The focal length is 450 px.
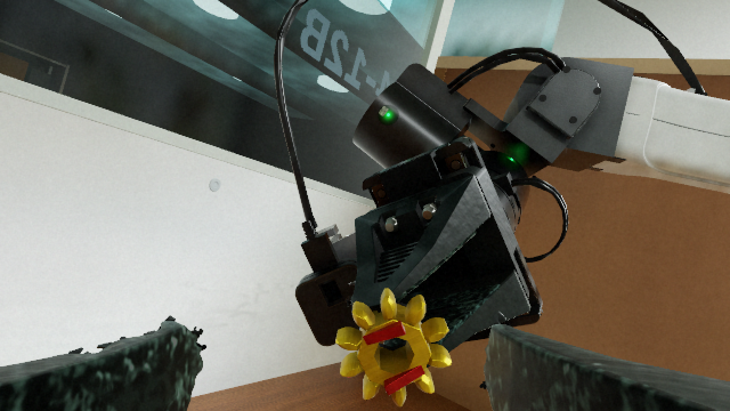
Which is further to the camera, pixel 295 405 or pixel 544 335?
pixel 544 335

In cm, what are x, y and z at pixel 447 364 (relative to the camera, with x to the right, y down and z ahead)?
(2.8, 5.3, 14.9)

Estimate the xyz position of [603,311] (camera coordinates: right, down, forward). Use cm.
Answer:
(46.8, 20.7, 87.4)

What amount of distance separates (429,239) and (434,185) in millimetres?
47

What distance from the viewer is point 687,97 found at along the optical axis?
0.278m

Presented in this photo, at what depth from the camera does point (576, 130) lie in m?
0.265

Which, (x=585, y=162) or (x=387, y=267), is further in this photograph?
(x=585, y=162)

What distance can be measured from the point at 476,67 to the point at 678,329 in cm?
78.3

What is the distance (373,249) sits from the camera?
0.201 m

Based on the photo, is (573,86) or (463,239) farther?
(573,86)

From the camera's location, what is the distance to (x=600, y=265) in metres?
0.889

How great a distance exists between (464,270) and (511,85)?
0.919m

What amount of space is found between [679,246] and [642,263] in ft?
0.220

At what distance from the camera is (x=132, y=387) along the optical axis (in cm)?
7.0

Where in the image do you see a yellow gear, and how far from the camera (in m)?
(388,364), 0.155 m

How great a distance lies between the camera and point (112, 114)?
1.882 feet

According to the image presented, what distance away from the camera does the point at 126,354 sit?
0.068 m

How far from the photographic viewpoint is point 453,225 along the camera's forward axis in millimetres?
186
